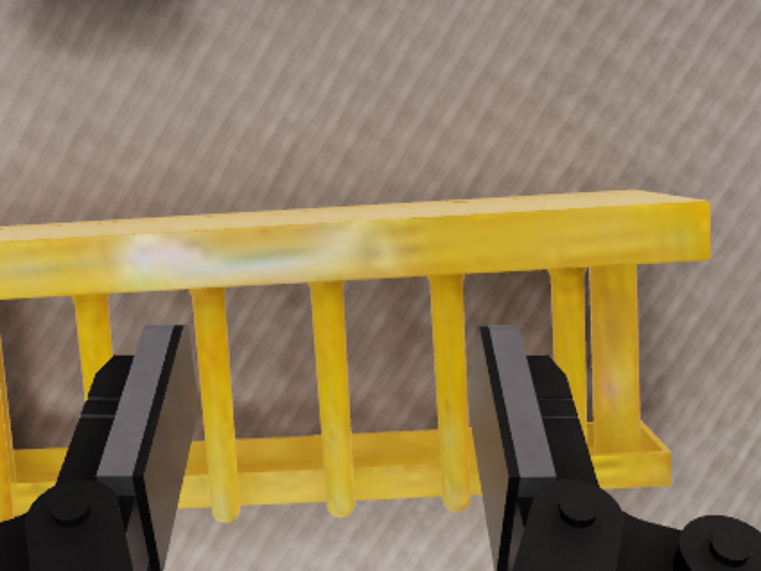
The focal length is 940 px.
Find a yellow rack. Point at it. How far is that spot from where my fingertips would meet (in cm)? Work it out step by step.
Where the fingertips would meet: at (332, 378), depth ~ 16.4 cm
Yellow rack: at (157, 243), depth ~ 23.0 cm
Ahead = object depth - fingertip depth = 23.0 - 16.4 = 6.6 cm
Right of the fingertips ~ -4.4 cm
Down from the fingertips ~ -2.6 cm
Straight-line distance = sqrt(ahead**2 + right**2 + down**2) = sqrt(6.6**2 + (-4.4)**2 + (-2.6)**2) = 8.3 cm
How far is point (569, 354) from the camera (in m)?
0.238
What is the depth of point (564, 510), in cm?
12.3
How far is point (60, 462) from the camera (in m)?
0.309
